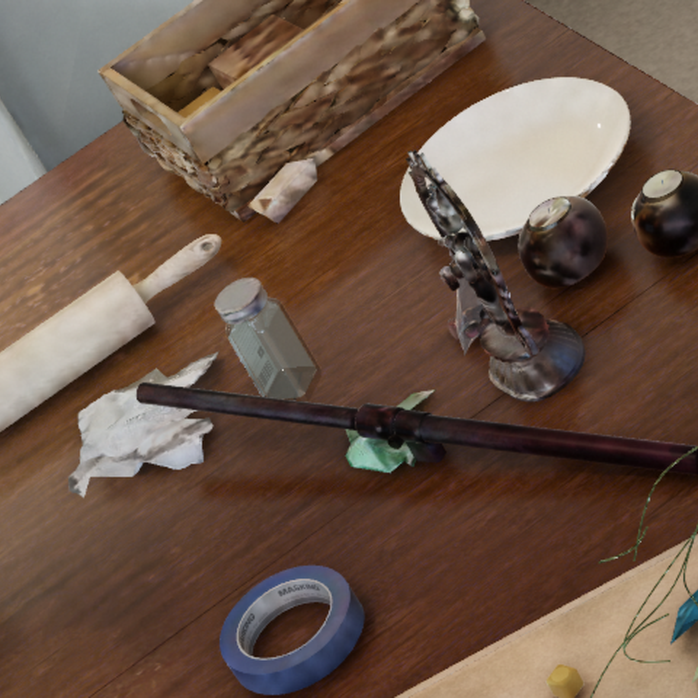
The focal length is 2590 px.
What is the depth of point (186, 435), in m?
2.196
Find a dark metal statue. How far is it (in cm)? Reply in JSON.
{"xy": [554, 348], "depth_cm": 205.9}
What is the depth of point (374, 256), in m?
2.301
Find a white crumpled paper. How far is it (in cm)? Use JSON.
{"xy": [118, 447], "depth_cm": 219.0}
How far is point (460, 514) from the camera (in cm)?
199.1
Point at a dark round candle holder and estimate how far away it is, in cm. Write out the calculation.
Location: (556, 210)
Opposite edges: (530, 226), (569, 200)
Size in the image = √((569 − 530)² + (226 − 200)²) = 47 px
Physical size ≈ 3.9 cm
Depth = focal length × physical size ÷ size in the image = 2590 × 3.9 ÷ 47 = 214.9 cm
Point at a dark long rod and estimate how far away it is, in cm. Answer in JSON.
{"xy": [419, 435], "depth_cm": 202.3}
